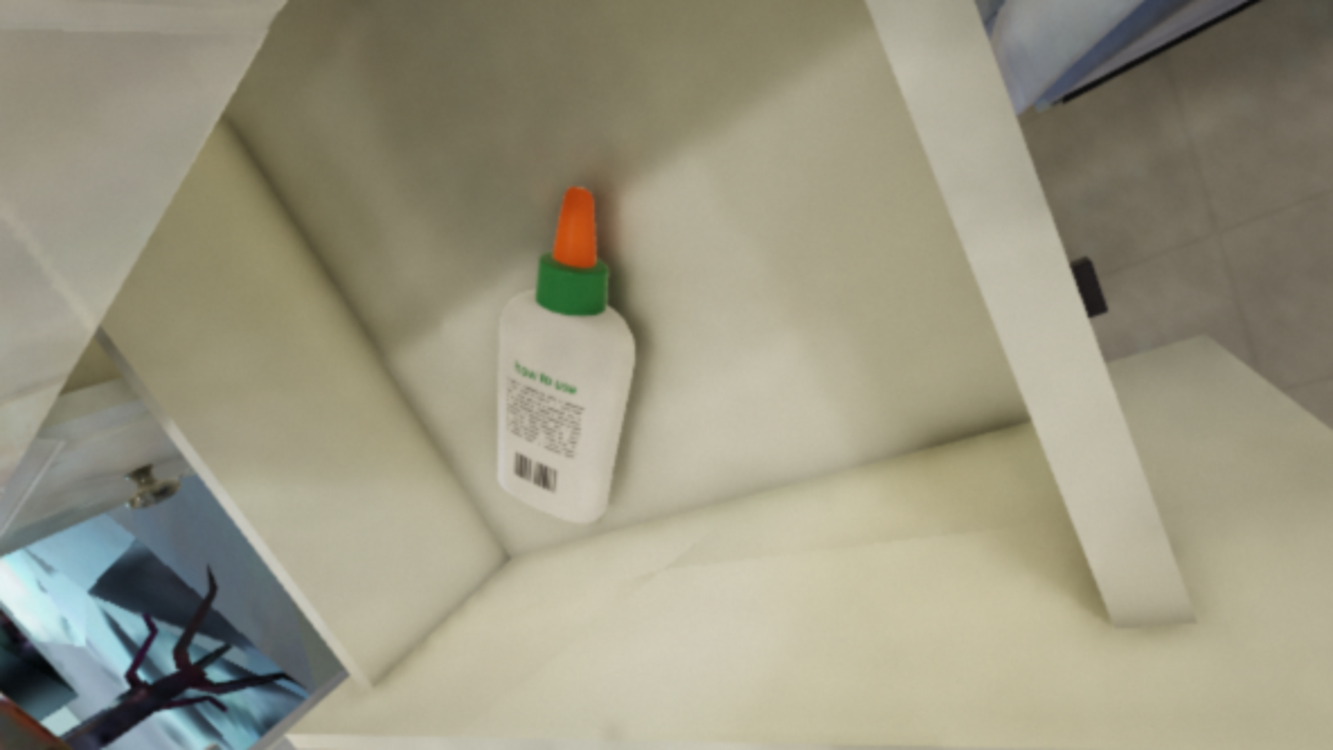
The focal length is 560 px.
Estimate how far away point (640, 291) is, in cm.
22.7
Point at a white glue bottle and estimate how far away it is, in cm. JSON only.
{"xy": [584, 390], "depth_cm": 22.6}
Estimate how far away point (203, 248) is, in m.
0.26
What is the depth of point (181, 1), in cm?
7.2
